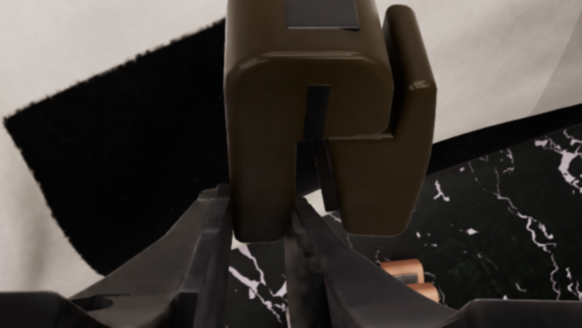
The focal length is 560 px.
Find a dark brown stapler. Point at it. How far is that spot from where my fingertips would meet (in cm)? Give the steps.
Where the fingertips would meet: at (258, 189), depth ≈ 13.9 cm
Dark brown stapler: at (381, 125), depth ≈ 10.7 cm
Ahead = object depth - fingertip depth = 10.7 - 13.9 = -3.2 cm
Right of the fingertips ≈ 2.3 cm
Down from the fingertips ≈ -1.5 cm
Straight-line distance = √(ahead² + right² + down²) = √((-3.2)² + 2.3² + (-1.5)²) = 4.2 cm
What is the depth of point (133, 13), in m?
0.19
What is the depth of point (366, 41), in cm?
9.7
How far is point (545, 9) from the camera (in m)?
0.21
